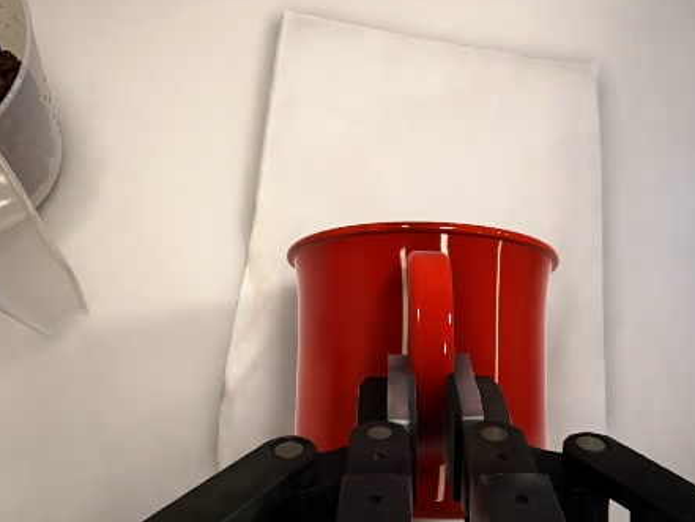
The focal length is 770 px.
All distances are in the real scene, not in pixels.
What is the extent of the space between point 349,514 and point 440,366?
6.5 centimetres

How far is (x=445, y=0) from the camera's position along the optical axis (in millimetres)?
345

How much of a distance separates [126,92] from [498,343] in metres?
0.18

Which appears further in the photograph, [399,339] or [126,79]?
[126,79]

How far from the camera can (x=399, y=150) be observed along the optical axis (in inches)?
12.39

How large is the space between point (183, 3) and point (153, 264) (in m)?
0.11

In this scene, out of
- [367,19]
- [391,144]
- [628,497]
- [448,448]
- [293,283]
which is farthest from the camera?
[367,19]

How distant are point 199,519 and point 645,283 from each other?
0.25 metres

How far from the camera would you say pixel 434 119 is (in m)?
0.32

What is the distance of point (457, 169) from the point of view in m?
0.32

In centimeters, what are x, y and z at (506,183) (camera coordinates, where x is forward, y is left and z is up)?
(31.7, -6.7, 3.2)

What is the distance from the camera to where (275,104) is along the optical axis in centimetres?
31.2

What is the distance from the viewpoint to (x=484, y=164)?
12.52 inches

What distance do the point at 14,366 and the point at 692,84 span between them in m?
0.32

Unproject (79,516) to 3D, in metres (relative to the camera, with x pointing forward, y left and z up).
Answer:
(0.268, 0.091, -0.087)

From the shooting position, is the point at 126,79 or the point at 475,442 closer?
the point at 475,442

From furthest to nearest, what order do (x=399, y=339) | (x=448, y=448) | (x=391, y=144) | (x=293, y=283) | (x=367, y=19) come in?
1. (x=367, y=19)
2. (x=391, y=144)
3. (x=293, y=283)
4. (x=399, y=339)
5. (x=448, y=448)

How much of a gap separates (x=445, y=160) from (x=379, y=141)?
29 mm

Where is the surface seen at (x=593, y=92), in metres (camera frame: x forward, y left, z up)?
(0.331, -0.108, 0.074)

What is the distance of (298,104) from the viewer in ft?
1.03

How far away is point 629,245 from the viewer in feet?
1.07

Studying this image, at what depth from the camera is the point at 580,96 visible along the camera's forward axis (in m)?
0.33

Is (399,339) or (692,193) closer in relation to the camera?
(399,339)
